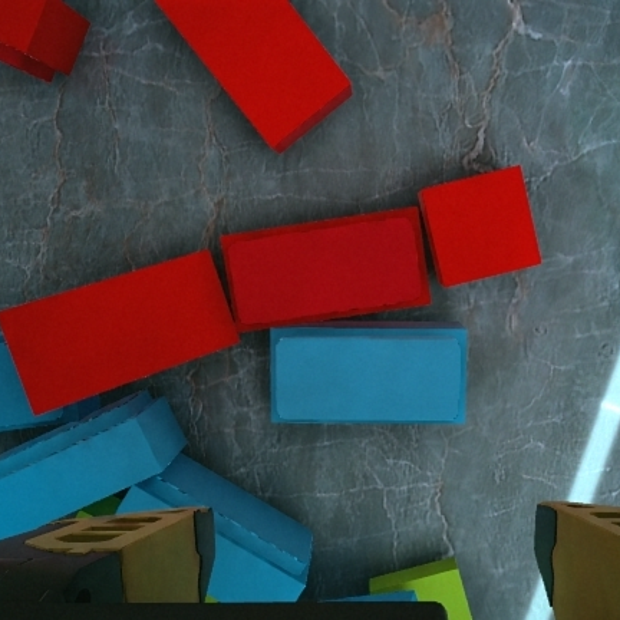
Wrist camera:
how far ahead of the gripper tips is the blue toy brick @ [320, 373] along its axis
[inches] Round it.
around 2in
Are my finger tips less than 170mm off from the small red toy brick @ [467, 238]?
yes
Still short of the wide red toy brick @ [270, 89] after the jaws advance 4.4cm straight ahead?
yes
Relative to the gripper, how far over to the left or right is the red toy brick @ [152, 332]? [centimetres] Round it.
7cm to the left
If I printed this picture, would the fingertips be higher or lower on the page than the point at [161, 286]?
lower
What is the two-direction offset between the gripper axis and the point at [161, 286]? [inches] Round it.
3in to the left, then 2in up
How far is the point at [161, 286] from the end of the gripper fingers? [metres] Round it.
around 0.10m
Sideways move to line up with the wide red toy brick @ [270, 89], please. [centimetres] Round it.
3cm to the left
